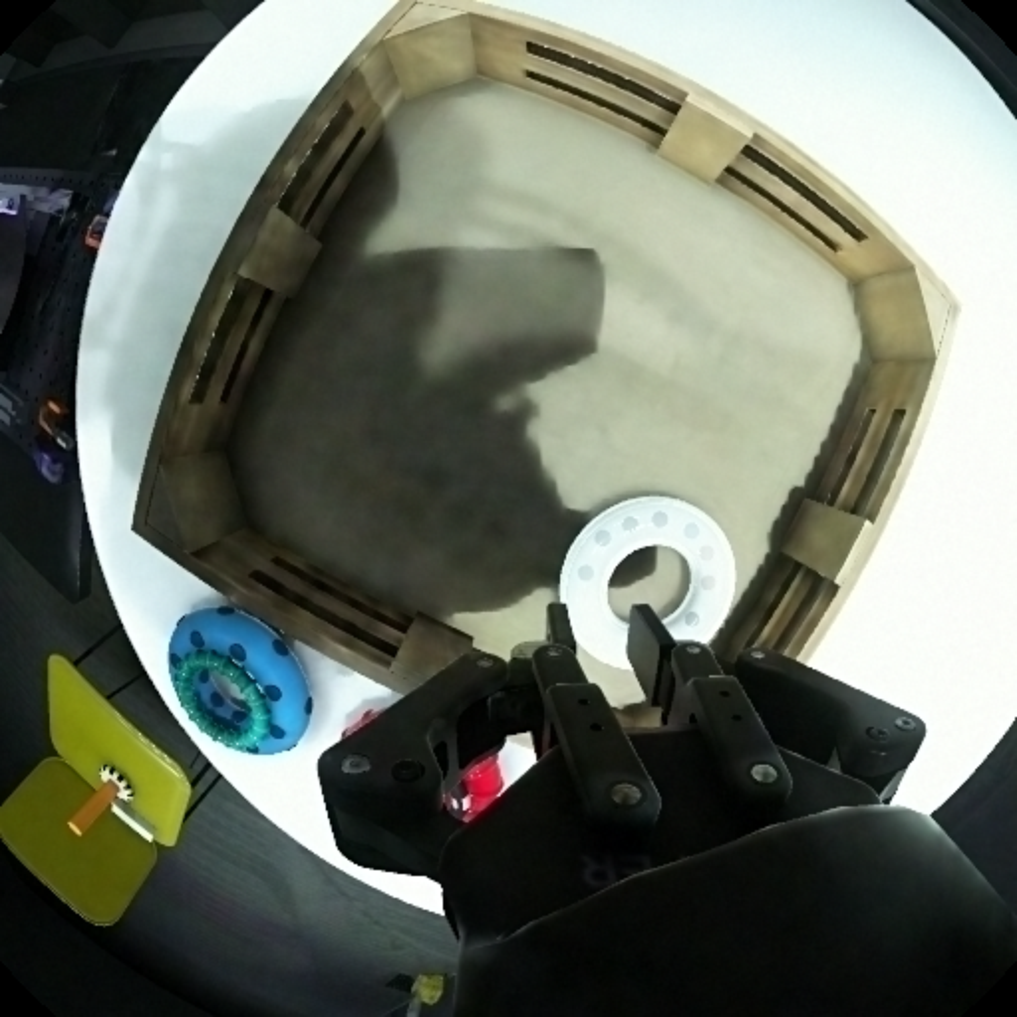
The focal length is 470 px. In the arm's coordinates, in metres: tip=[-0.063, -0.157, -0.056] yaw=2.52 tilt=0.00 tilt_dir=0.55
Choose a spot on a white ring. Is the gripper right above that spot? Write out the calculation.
White ring: at (598, 553)
Going straight down, the gripper lands at: (586, 594)
Gap right in the image: about 0.004 m
Gap up in the image: about 0.018 m
Image right, in the arm's axes = (cos(yaw), sin(yaw)) = (cos(2.52), sin(2.52)) = (-0.813, 0.582)
Image up, in the arm's axes = (-sin(yaw), cos(yaw)) = (-0.582, -0.813)
Move = gap right * image right + gap up * image up = 0.004 * (-0.813, 0.582) + 0.018 * (-0.582, -0.813) = (-0.014, -0.012) m
New position = tip + move = (-0.063, -0.157) + (-0.014, -0.012) = (-0.077, -0.169) m
Length of the move = sqrt((-0.014)^2 + (-0.012)^2) = 0.018 m
Lined up (within 0.02 m)? 0.018 < 0.02, so yes
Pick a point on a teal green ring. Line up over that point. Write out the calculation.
Teal green ring: at (245, 735)
Going straight down, the gripper lands at: (586, 594)
Gap right in the image: about -0.176 m
Gap up in the image: about -0.093 m
Image right, in the arm's axes = (cos(yaw), sin(yaw)) = (cos(2.52), sin(2.52)) = (-0.813, 0.582)
Image up, in the arm's axes = (-sin(yaw), cos(yaw)) = (-0.582, -0.813)
Move = gap right * image right + gap up * image up = -0.176 * (-0.813, 0.582) + (-0.093) * (-0.582, -0.813) = (0.197, -0.027) m
New position = tip + move = (-0.063, -0.157) + (0.197, -0.027) = (0.134, -0.184) m
Length of the move = sqrt(0.197^2 + (-0.027)^2) = 0.199 m
Lined up to begin with (within 0.02 m)? 0.199 >= 0.02, so no
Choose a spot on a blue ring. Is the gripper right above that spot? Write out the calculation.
Blue ring: at (275, 670)
Going straight down, the gripper lands at: (586, 594)
Gap right in the image: about -0.152 m
Gap up in the image: about -0.051 m
Image right, in the arm's axes = (cos(yaw), sin(yaw)) = (cos(2.52), sin(2.52)) = (-0.813, 0.582)
Image up, in the arm's axes = (-sin(yaw), cos(yaw)) = (-0.582, -0.813)
Move = gap right * image right + gap up * image up = -0.152 * (-0.813, 0.582) + (-0.051) * (-0.582, -0.813) = (0.153, -0.047) m
New position = tip + move = (-0.063, -0.157) + (0.153, -0.047) = (0.090, -0.204) m
Length of the move = sqrt(0.153^2 + (-0.047)^2) = 0.160 m
Lined up (within 0.02 m)? 0.160 >= 0.02, so no
